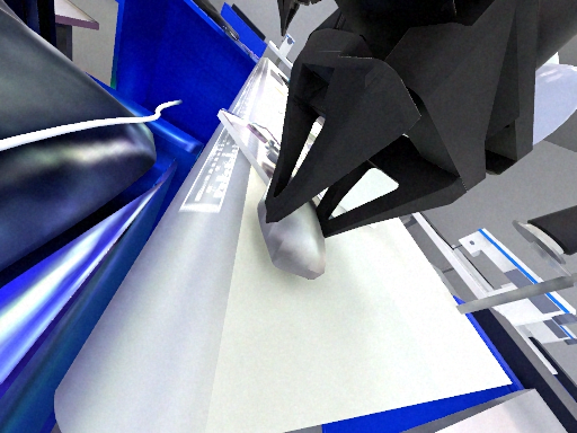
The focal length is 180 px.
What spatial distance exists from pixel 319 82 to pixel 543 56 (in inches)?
2.70

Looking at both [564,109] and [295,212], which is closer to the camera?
[295,212]

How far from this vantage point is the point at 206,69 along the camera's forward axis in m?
1.10

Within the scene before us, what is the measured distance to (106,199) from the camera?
0.10 meters

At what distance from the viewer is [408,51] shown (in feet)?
0.16

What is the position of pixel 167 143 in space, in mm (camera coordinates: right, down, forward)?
(-110, -66, 163)

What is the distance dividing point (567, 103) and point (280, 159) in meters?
0.24

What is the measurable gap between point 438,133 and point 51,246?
0.576 feet

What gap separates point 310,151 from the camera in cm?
6.7

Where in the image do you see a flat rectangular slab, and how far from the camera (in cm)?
[250, 141], 17.4 cm

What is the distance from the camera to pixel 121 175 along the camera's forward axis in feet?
0.35

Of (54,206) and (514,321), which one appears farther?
(514,321)

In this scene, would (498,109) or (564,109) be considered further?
(564,109)

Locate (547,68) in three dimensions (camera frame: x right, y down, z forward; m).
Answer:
(0.194, -0.111, 0.134)

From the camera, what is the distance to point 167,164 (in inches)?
6.39

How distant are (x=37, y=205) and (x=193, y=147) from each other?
124mm

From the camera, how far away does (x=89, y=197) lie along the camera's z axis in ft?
0.29

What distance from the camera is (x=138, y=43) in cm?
86.9
